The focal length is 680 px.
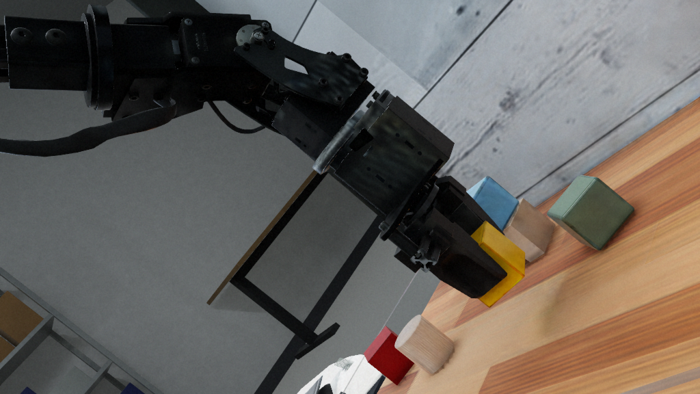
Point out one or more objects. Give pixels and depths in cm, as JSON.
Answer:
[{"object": "green cube", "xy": [595, 213], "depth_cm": 37.0}, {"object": "yellow cube", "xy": [487, 239], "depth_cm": 36.1}, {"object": "cylinder", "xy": [426, 343], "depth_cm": 45.9}]

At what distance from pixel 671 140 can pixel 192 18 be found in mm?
276

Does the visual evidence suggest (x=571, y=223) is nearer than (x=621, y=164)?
Yes

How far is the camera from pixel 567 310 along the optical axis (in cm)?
35.9

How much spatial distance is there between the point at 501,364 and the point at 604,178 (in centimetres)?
14.7

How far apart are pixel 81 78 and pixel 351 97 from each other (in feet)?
0.440

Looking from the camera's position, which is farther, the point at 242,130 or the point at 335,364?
the point at 335,364

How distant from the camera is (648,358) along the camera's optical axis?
269 mm

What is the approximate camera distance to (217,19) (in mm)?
345

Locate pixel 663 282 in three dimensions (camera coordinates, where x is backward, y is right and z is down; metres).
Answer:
(-0.298, 0.137, 0.037)

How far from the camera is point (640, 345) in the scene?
0.280 m

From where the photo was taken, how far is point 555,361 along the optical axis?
33.2 cm

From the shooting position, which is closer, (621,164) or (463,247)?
(463,247)

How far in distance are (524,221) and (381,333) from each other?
0.156 metres

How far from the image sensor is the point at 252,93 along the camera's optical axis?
0.367 m

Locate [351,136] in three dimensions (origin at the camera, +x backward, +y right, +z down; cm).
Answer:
(-35.0, 0.1, -3.1)

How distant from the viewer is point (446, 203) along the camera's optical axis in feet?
1.250

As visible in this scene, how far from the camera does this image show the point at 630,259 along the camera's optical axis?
13.32 inches
